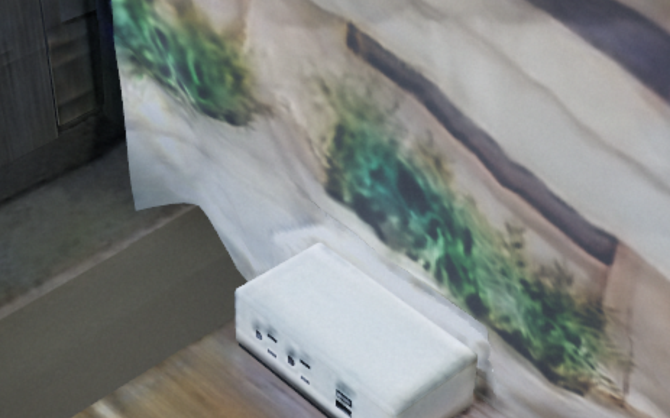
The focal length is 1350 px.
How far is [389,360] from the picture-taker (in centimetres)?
78.1

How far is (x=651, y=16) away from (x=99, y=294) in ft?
5.516

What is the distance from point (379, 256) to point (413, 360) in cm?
8.9

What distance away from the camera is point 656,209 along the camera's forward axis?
61.4cm

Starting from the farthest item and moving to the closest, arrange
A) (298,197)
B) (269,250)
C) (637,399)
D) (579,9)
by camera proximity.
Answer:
(269,250)
(298,197)
(637,399)
(579,9)

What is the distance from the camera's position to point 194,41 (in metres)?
0.828

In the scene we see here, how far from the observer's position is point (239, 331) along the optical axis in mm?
843

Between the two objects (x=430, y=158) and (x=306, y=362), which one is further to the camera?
(x=306, y=362)

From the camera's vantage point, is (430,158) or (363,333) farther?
(363,333)

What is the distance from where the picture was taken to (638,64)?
592 millimetres

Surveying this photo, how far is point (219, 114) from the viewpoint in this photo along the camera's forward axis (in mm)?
867

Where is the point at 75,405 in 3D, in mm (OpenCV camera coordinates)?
(-374, 284, 1979)

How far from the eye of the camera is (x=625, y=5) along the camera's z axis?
583 mm

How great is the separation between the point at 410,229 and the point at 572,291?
0.452 feet

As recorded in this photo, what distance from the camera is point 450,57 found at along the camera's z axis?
69.6 cm

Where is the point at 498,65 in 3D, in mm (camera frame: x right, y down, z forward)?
(82, -72, 670)

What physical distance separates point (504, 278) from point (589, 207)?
0.320 feet
